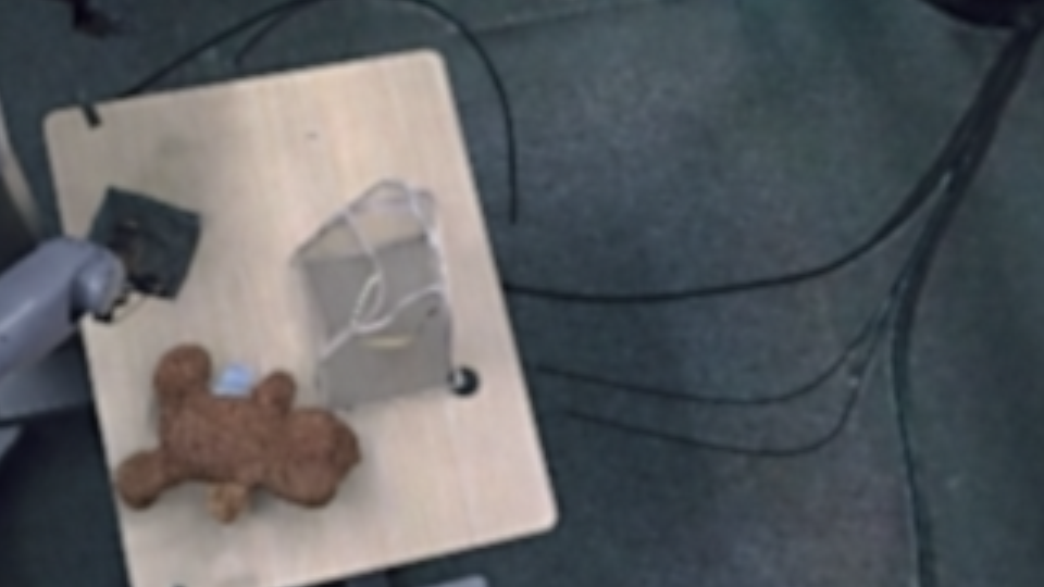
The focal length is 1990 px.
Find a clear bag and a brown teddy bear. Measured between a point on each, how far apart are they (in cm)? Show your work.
Clear bag: at (383, 246), depth ~ 299.2 cm
Brown teddy bear: at (324, 451), depth ~ 276.2 cm
Offset across the image ~ 31.0 cm
Depth offset = 299.2 - 276.2 = 23.0 cm
Distance = sqrt(offset across the image**2 + depth offset**2) = sqrt(31.0**2 + 23.0**2) = 38.6 cm
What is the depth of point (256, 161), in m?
3.008
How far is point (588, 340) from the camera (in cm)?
365.0
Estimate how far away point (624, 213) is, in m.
3.740
